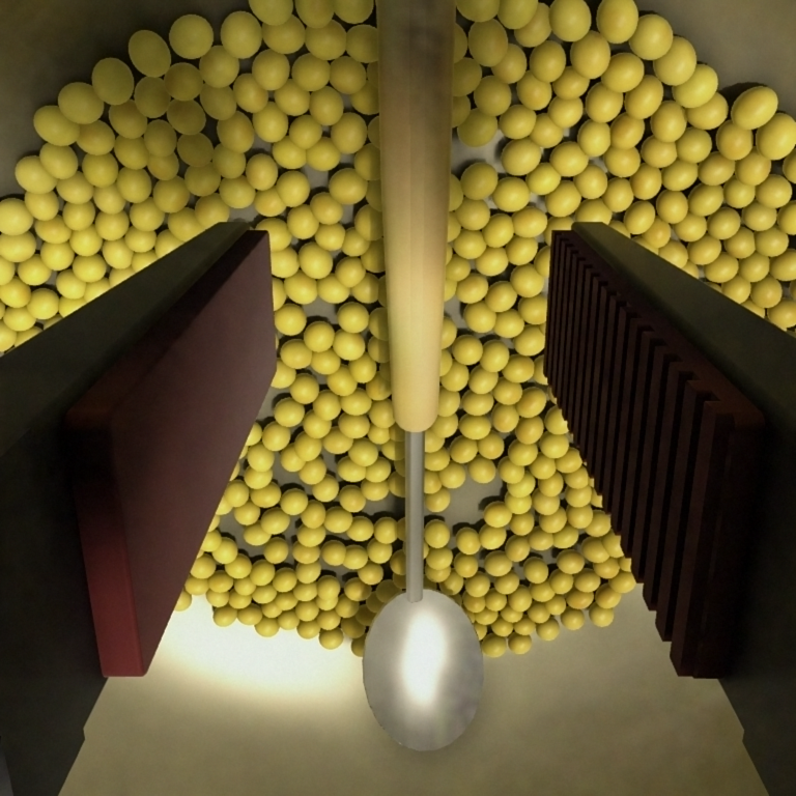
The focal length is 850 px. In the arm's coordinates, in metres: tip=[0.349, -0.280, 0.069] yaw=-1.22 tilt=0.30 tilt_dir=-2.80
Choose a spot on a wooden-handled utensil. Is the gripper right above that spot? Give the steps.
Wooden-handled utensil: pixel (426, 674)
Spot straight below the gripper: (410, 208)
Error right in the image ~ 0.006 m
Error up in the image ~ -0.145 m
Image right, in the arm's axes = (cos(yaw), sin(yaw)) = (cos(-1.22), sin(-1.22)) = (0.344, -0.939)
Image up, in the arm's axes = (-sin(yaw), cos(yaw)) = (0.939, 0.344)
Move = error right * image right + error up * image up = 0.006 * (0.344, -0.939) + (-0.145) * (0.939, 0.344) = (-0.134, -0.056) m
Target = tip + move = (0.349, -0.280) + (-0.134, -0.056) = (0.215, -0.336) m
Length of the move = sqrt((-0.134)**2 + (-0.056)**2) = 0.145 m
Lined up (within 0.02 m)? 0.145 >= 0.02, so no
